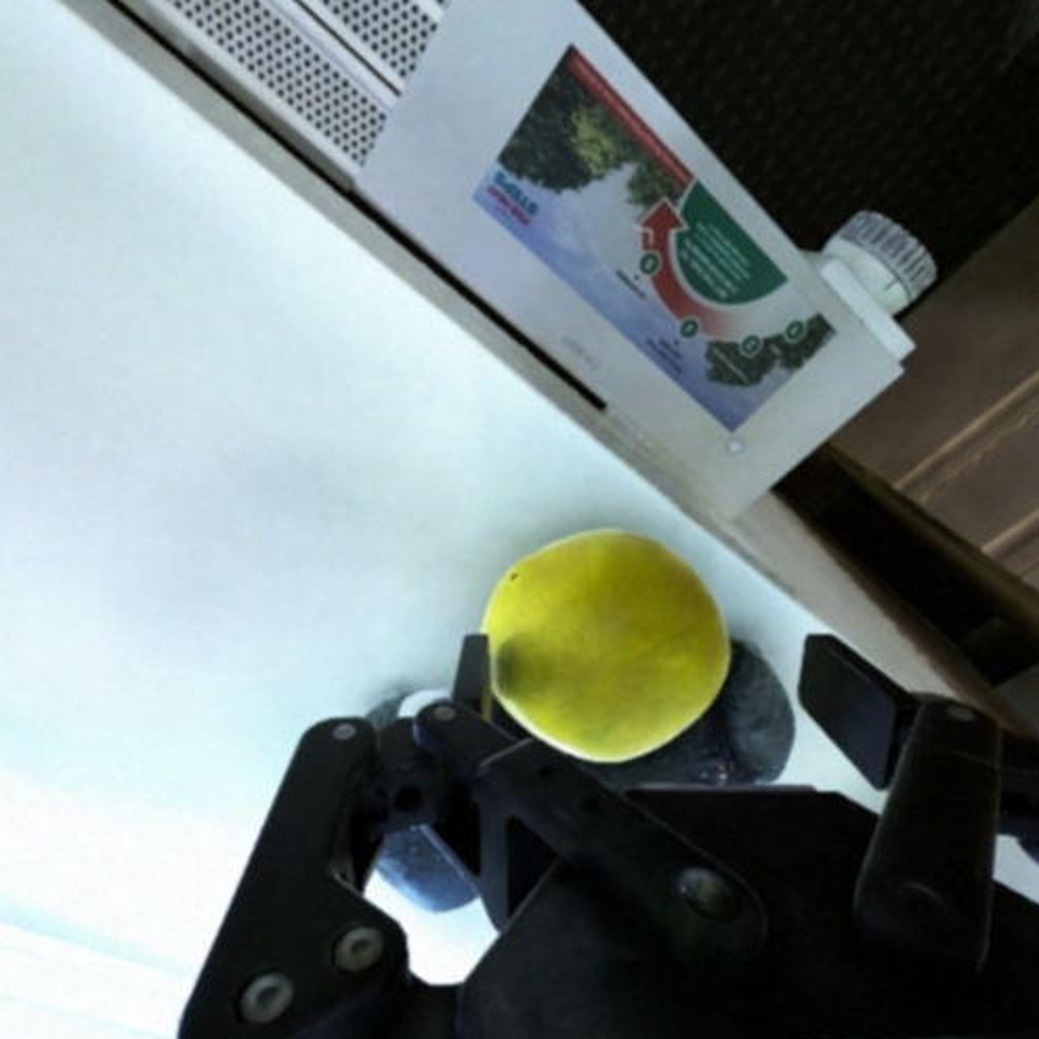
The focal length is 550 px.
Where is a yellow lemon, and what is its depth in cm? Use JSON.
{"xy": [616, 611], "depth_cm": 14.3}
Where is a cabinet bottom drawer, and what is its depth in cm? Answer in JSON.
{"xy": [1012, 345], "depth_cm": 61.8}
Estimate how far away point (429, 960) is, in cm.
36.1
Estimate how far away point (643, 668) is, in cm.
14.3
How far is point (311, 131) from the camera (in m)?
0.27
